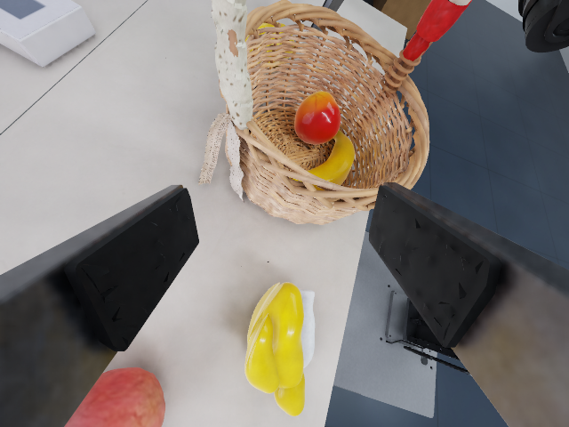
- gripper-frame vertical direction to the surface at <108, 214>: down
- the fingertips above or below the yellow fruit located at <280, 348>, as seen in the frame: above
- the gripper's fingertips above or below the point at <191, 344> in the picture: above
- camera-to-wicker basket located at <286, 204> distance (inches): 6.9
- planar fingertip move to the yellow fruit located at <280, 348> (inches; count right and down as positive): -0.1, +4.4
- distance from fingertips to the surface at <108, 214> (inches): 8.4
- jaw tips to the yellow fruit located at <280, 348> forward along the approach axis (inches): 0.6
